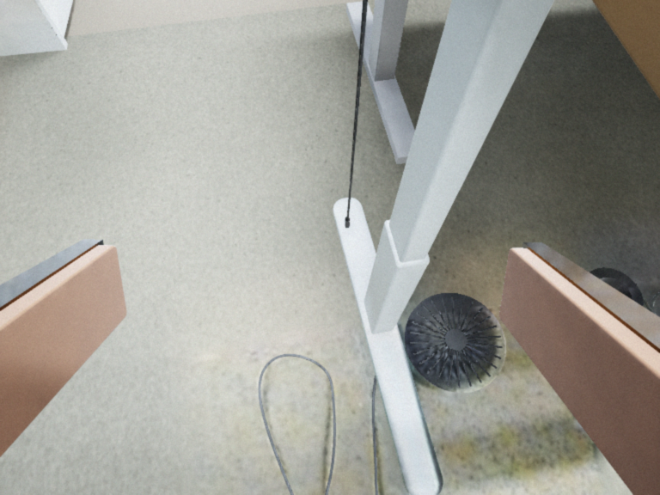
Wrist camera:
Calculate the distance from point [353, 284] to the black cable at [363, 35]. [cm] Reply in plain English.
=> Point [353, 284] and the black cable at [363, 35] are 58 cm apart.
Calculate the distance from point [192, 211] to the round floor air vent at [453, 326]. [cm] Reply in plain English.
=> Point [192, 211] and the round floor air vent at [453, 326] are 69 cm apart.
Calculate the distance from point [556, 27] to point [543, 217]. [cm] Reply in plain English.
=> Point [556, 27] and point [543, 217] are 75 cm apart.
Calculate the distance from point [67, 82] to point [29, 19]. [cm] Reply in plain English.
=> Point [67, 82] and point [29, 19] are 19 cm apart.
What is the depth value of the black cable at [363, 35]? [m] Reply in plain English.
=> In camera coordinates, the black cable at [363, 35] has a depth of 0.53 m.
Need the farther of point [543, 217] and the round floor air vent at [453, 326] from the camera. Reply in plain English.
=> Comparing point [543, 217] with the round floor air vent at [453, 326], the object at greater depth is point [543, 217].
